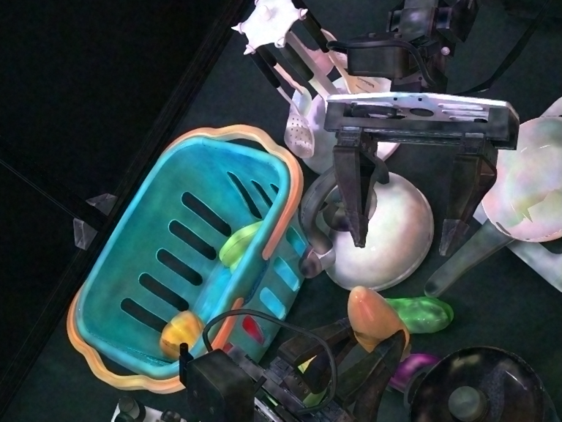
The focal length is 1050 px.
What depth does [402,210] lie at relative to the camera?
1001mm

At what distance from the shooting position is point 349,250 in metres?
1.003

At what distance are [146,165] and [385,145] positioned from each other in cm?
33.1

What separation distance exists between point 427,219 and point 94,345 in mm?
345

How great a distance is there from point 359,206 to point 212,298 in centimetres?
35.3

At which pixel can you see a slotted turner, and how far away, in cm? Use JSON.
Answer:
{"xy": [353, 85], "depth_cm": 108.9}

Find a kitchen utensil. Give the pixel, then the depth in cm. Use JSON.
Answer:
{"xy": [294, 61], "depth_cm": 101.4}

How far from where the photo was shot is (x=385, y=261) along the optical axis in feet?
3.276

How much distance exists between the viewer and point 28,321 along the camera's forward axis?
124.1cm

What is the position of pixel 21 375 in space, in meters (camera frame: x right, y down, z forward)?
(-0.303, 0.192, 1.221)

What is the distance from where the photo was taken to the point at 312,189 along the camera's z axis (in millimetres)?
977

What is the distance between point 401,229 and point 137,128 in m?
0.435

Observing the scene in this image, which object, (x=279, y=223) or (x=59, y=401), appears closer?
(x=279, y=223)

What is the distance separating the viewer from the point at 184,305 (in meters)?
1.152

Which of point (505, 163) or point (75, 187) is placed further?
point (75, 187)

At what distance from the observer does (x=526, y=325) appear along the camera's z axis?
36.88 inches

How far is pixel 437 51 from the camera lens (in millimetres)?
739

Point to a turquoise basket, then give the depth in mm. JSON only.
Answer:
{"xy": [110, 335], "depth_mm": 1053}

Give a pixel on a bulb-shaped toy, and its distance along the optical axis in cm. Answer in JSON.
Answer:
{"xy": [370, 332], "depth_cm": 77.9}

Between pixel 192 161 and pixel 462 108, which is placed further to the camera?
pixel 192 161

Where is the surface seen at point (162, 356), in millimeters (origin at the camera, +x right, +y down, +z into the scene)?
(-124, 152, 1095)
